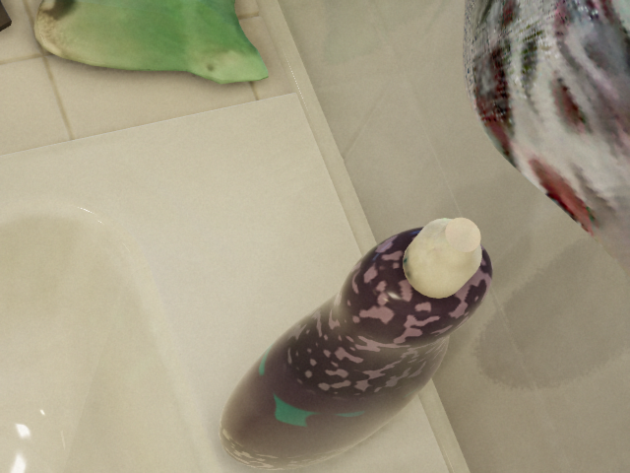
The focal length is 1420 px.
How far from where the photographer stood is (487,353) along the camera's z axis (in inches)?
27.39

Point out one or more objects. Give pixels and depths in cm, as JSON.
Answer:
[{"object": "dish soap", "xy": [354, 365], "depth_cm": 59.4}]

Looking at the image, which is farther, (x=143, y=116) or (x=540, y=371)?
(x=143, y=116)

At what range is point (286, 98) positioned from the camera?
82.0 cm

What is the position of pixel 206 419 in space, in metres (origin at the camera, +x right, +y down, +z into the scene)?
(-0.056, 0.094, 0.730)

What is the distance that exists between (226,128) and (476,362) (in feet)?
0.664

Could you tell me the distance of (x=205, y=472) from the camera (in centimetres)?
72.3

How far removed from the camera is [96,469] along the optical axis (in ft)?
2.826

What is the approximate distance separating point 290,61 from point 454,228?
0.324 m

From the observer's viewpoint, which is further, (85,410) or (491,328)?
(85,410)

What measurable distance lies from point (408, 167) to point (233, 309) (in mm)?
122

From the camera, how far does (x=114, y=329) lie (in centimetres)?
80.5

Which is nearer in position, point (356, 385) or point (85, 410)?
point (356, 385)

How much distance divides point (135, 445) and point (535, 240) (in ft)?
0.980

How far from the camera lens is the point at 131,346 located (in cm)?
78.4

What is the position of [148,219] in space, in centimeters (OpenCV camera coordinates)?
(-9.0, -0.9, 76.7)

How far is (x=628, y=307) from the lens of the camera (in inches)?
22.66

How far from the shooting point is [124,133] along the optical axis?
783 millimetres
